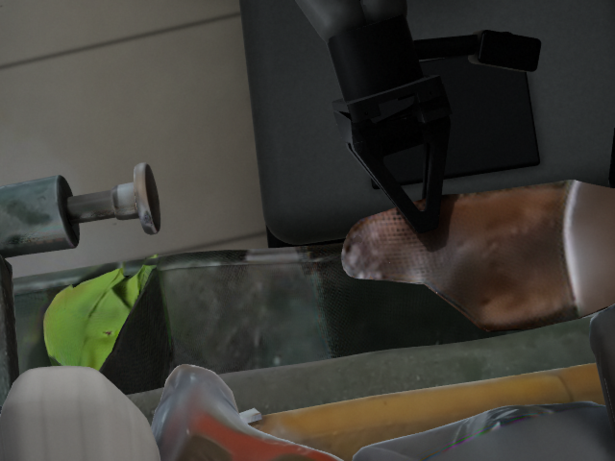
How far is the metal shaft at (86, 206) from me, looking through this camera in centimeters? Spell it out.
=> One hundred thirty centimetres.
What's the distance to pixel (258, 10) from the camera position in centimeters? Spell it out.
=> Two hundred forty-two centimetres.
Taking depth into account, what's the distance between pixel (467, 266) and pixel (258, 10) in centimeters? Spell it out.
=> One hundred eleven centimetres.
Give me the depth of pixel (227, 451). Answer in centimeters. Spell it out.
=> One hundred eleven centimetres.
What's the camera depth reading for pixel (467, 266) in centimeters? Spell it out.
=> One hundred thirty-seven centimetres.
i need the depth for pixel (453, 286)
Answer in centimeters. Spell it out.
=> One hundred thirty-seven centimetres.
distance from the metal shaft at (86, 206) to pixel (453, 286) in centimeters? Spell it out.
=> Twenty-six centimetres.
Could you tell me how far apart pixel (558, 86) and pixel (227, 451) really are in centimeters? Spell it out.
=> One hundred thirty-one centimetres.
